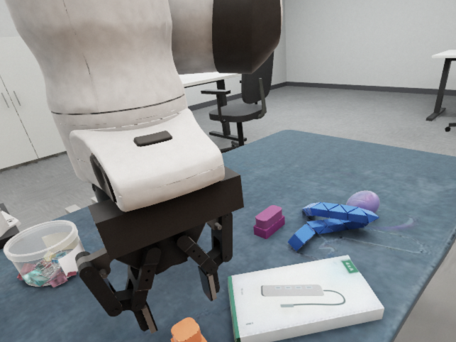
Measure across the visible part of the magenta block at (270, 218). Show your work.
True size ≈ 7.2 cm
Opposite edges: (253, 233), (282, 210)
Size in the image = √((282 − 253)² + (233 − 210)²) = 37 px
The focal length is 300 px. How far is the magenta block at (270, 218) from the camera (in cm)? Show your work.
Depth = focal length × true size / size in the image = 300 × 7.2 / 37 = 58.4 cm
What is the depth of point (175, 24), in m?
0.227
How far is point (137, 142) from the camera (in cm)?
17.1
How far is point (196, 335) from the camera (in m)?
0.339
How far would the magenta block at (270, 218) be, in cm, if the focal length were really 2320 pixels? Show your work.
Depth = focal length × true size / size in the image = 2320 × 7.2 / 37 = 451.5 cm
